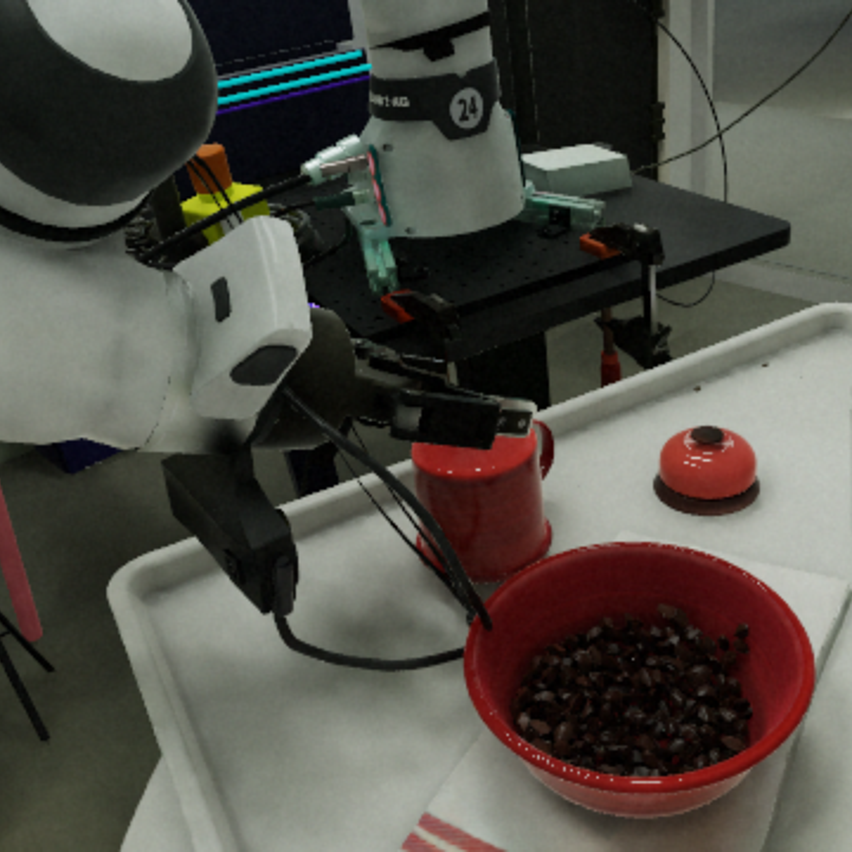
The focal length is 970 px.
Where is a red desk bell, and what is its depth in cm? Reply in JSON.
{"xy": [720, 483], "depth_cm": 62.9}
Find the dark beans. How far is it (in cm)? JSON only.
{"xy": [614, 723], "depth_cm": 48.5}
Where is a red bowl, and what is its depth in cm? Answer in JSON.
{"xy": [784, 673], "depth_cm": 45.5}
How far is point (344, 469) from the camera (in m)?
2.138
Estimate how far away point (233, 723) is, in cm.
53.0
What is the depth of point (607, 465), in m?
0.707
